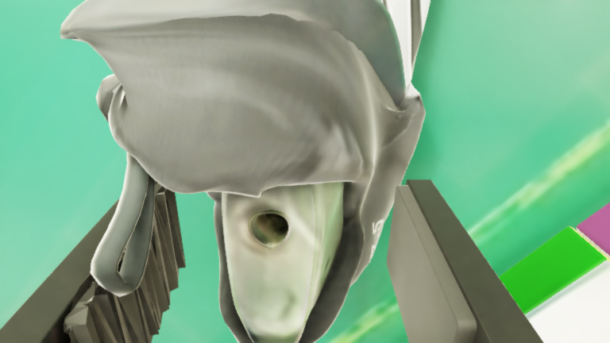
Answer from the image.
Give me the in-plane correction for aiming the gripper at point [67, 244].
Options: 14.1 cm to the left and 8.4 cm down | 14.1 cm to the right and 8.4 cm up | 14.1 cm to the left and 8.4 cm up | 14.1 cm to the right and 8.4 cm down
14.1 cm to the left and 8.4 cm down
teleop check: sideways distance from claw to point [548, 132]?
Options: 11.2 cm to the left | 11.2 cm to the right
11.2 cm to the right
sideways offset point [40, 86] vs gripper
Options: 13.8 cm to the left | 13.8 cm to the right
13.8 cm to the left
How far ahead along the tool axis is point [40, 86] from the TCP?
Options: 5.7 cm | 11.6 cm
11.6 cm
